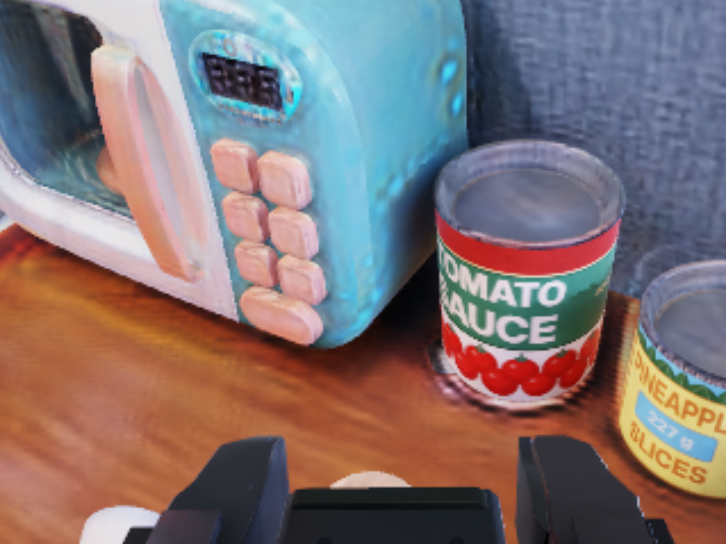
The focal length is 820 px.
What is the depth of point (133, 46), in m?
0.280
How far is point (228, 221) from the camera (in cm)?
30.5
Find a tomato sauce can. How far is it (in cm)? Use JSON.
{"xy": [506, 285], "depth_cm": 28.8}
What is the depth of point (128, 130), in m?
0.298
